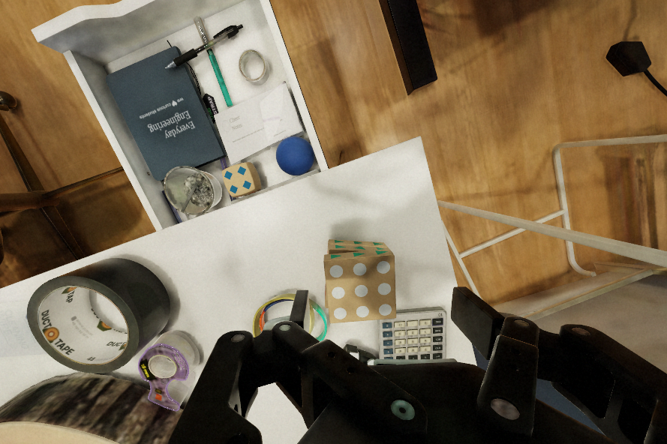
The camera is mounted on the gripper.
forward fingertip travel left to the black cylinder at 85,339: 69 mm
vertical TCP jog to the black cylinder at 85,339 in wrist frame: 84 mm down
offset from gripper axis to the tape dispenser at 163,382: 203 mm to the left and 136 mm down
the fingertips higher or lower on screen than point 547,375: higher
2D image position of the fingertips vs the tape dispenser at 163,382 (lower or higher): higher
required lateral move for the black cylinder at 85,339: left
